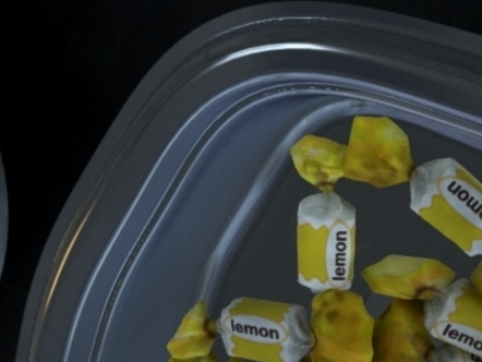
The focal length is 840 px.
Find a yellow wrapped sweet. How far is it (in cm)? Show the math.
Position in the image: (321, 265)
Opposite edges: (320, 137), (329, 288)
Apparent size = sqrt((329 - 320)^2 + (288 - 137)^2) = 151 px
True size ≈ 3.7 cm
Depth = focal length * true size / apparent size = 840 * 3.7 / 151 = 20.6 cm
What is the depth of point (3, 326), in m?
0.25
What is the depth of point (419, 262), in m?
0.20
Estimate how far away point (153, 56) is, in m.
0.21
